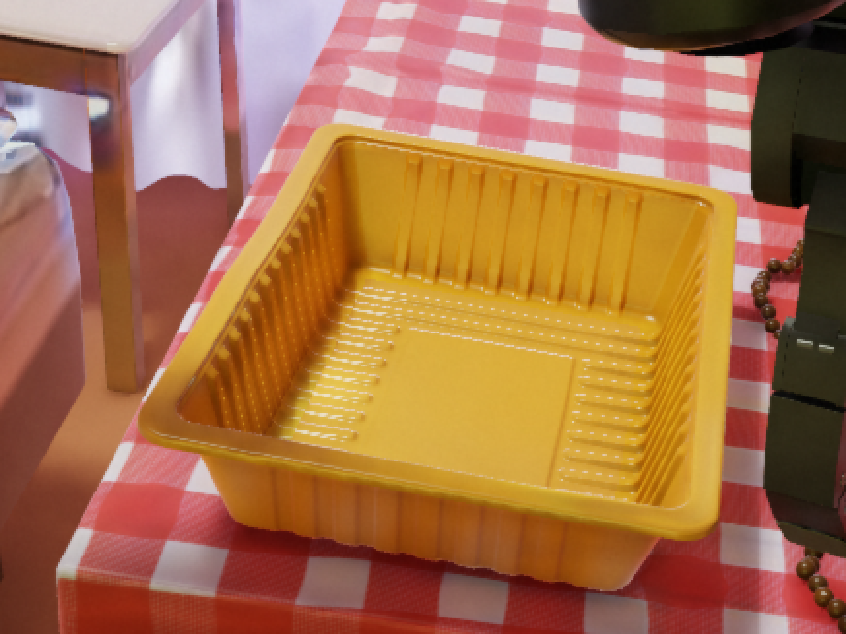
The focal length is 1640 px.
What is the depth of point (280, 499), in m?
0.60
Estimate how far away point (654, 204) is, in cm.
76.6
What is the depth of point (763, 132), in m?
0.49
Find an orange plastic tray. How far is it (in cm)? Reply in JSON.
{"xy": [486, 380], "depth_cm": 72.1}
